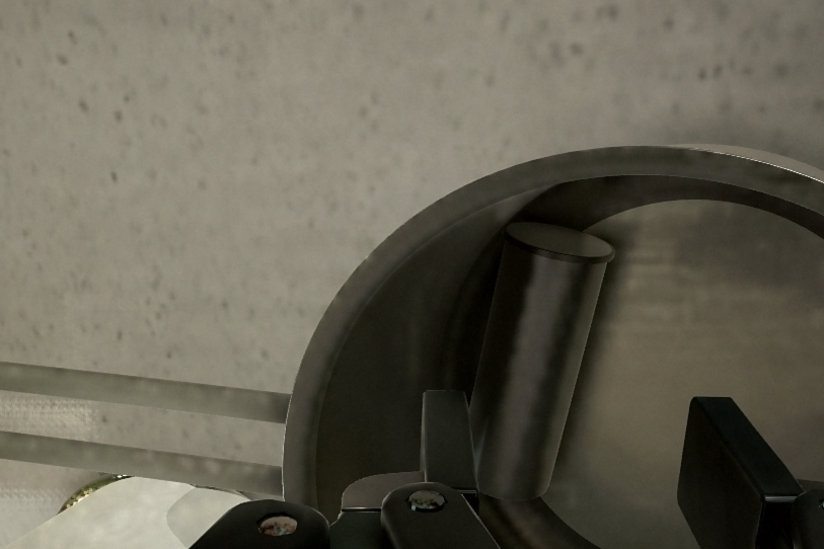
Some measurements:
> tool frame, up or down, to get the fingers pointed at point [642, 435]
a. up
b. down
b
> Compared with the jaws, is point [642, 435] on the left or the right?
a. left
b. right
b
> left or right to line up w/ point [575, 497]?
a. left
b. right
b
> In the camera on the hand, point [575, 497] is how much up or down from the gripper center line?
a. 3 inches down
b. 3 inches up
a
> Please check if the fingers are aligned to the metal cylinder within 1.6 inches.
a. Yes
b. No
a
